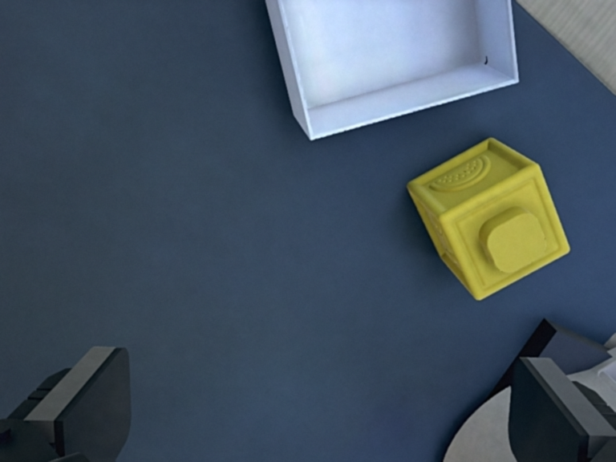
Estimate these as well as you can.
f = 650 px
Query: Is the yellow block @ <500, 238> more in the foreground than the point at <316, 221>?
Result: yes
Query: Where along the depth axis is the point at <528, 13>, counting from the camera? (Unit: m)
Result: approximately 0.321 m
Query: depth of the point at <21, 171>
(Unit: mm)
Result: approximately 309 mm
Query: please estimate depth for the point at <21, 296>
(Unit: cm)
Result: approximately 33.2 cm
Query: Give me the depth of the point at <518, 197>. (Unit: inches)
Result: approximately 11.8 in
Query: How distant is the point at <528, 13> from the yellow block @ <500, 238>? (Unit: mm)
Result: approximately 115 mm
